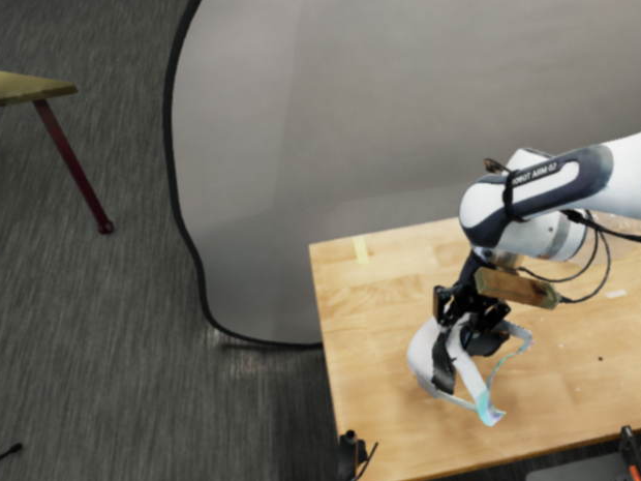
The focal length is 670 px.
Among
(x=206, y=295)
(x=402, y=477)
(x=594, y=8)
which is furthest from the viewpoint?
(x=206, y=295)

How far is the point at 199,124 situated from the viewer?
170.9cm

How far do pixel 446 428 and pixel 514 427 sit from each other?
0.123 m

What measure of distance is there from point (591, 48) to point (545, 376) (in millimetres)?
856

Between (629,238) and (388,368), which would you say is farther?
(388,368)

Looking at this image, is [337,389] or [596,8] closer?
[337,389]

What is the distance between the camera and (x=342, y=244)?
5.133 ft

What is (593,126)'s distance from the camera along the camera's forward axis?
1779mm

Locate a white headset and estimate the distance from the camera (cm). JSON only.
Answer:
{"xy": [433, 376], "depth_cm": 112.7}

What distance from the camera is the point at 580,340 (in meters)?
1.291

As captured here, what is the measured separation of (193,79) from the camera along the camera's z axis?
63.79 inches

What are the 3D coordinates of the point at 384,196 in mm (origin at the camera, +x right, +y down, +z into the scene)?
(181, -126, 1902)

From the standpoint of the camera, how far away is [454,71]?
5.382 ft

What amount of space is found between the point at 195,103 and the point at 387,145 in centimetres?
49.8

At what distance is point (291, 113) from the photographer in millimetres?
1700

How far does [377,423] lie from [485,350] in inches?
9.48

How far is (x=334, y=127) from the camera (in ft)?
5.699

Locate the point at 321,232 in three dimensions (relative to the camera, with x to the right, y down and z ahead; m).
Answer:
(0.003, -0.024, 1.976)
